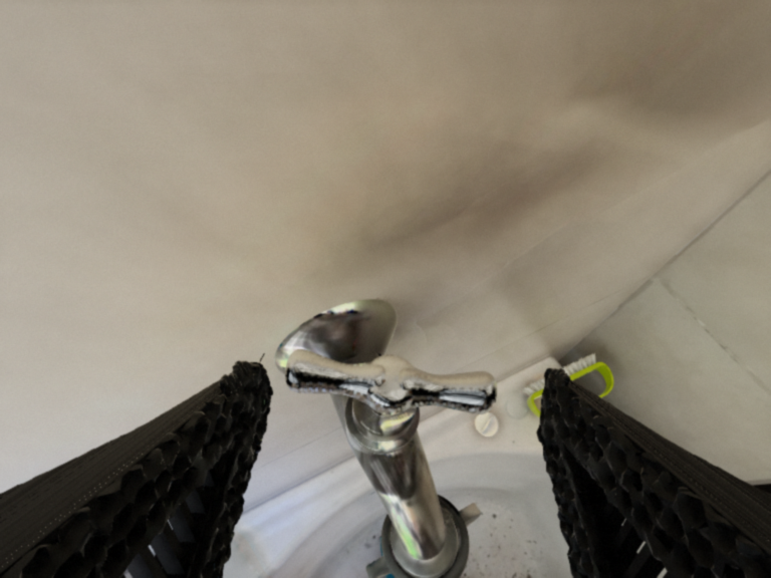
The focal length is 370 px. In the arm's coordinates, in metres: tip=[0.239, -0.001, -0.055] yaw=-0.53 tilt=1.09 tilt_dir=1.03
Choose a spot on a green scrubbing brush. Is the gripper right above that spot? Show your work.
Green scrubbing brush: pixel (586, 365)
Where the gripper would land: (400, 394)
Gap right in the image ≈ 0.226 m
Gap up in the image ≈ 0.130 m
Image right, in the arm's axes = (cos(yaw), sin(yaw)) = (cos(-0.53), sin(-0.53)) = (0.863, -0.506)
Image up, in the arm's axes = (-sin(yaw), cos(yaw)) = (0.506, 0.863)
Move = gap right · image right + gap up · image up = 0.226 · (0.863, -0.506) + 0.130 · (0.506, 0.863) = (0.261, -0.002) m
Target = tip + move = (0.239, -0.001) + (0.261, -0.002) = (0.500, -0.003) m
Distance to move = √(0.261² + (-0.002)²) = 0.261 m
Lined up (within 0.02 m)? 0.261 ≥ 0.02, so no
